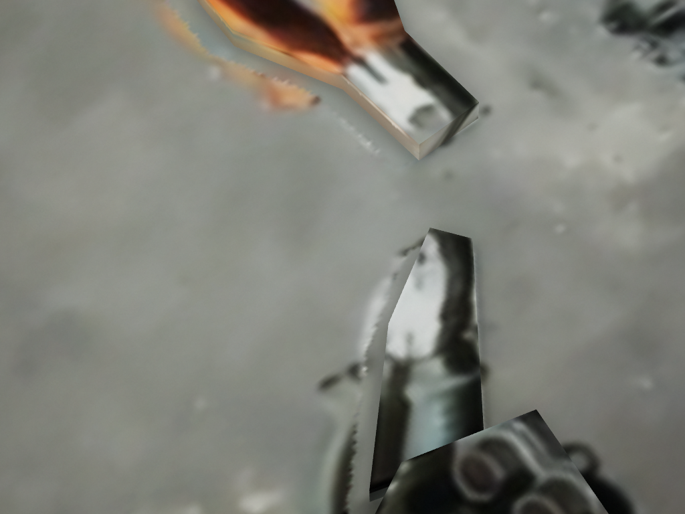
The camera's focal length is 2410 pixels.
Could you estimate how far point (417, 49) is from the camera?
1.22m
What distance is there between point (534, 455) and point (390, 415)?
0.08m
What is the direct line distance between point (417, 49) and point (403, 371)?
0.19m
Estimate the distance between the camera and point (390, 415).
1.11m
In this picture, how far from the camera is point (390, 111)?
1.20m
Give an estimate of the distance between point (465, 102) and point (390, 111).
0.04m
Is the camera more than 0.8m away from point (369, 13)?
yes
